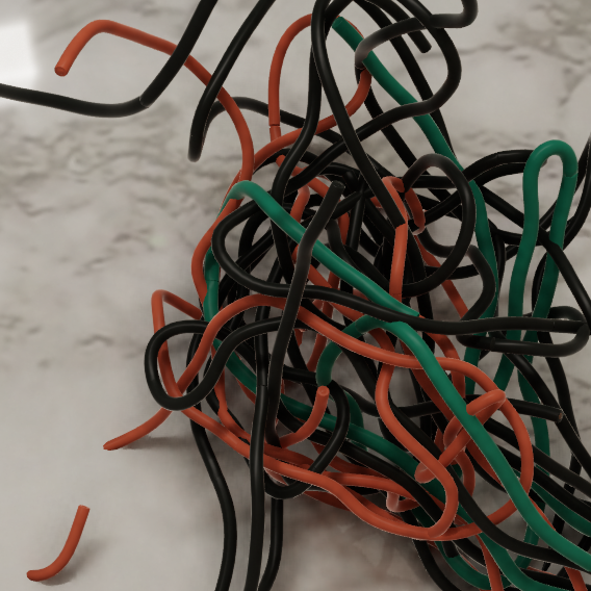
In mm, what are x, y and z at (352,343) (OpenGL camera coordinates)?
(10, -9, -430)

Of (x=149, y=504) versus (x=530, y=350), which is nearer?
(x=530, y=350)

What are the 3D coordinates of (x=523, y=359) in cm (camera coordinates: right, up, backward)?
(4.4, -1.2, -45.7)

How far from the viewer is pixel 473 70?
0.523 metres

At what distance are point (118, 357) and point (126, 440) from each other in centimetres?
1.8

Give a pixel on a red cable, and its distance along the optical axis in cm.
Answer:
[378,482], 45.0 cm

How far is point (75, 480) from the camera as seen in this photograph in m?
0.465

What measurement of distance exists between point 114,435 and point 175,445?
12mm

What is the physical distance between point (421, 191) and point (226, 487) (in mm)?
91

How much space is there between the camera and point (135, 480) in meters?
0.469

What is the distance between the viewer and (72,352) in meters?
0.474

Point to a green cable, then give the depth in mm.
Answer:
(324, 251), 436 mm

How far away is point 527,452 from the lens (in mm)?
429

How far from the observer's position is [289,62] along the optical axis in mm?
511

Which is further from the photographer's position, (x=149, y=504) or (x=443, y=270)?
(x=149, y=504)

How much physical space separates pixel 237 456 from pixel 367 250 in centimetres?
4.9

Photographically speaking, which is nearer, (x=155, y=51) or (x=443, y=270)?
(x=443, y=270)

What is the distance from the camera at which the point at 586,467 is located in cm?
46.2

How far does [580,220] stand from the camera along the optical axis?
475 millimetres
